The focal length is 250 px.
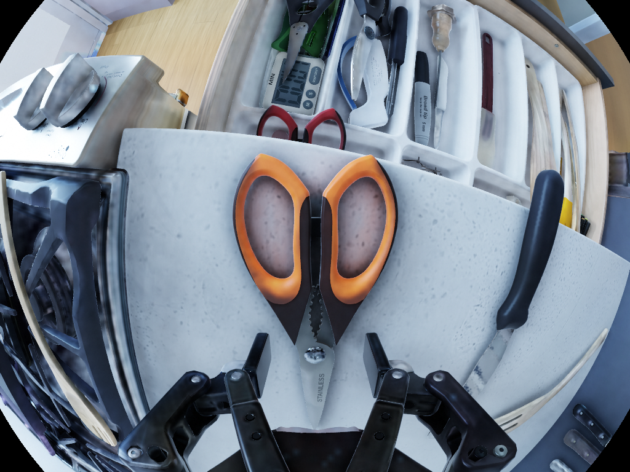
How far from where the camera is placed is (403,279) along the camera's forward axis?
0.492ft

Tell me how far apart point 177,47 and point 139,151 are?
52.73 inches

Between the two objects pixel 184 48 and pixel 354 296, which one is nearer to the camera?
pixel 354 296

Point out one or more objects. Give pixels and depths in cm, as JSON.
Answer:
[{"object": "orange handled scissors", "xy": [315, 361], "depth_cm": 14.8}, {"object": "slotted wooden turner", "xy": [520, 416], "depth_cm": 17.2}, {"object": "black handled knife", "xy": [538, 230], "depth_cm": 12.9}, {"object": "broad tip marker", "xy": [421, 134], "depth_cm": 26.4}]

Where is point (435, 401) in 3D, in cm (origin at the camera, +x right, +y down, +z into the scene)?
(5.4, 7.5, 8.5)

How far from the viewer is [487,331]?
159mm

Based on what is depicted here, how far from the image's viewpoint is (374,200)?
5.58 inches

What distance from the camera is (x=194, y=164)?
0.450 feet

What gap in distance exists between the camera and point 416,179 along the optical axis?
0.140 metres

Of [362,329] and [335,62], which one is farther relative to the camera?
[335,62]

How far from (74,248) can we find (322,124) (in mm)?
246

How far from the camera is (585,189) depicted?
25.5cm

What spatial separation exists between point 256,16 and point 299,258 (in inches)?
11.46

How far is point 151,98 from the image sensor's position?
15.4 centimetres

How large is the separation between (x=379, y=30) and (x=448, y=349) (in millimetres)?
364

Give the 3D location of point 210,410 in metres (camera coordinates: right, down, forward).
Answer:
(-0.048, 0.080, 0.087)

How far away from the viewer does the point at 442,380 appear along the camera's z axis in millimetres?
87

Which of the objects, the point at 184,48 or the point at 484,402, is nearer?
the point at 484,402
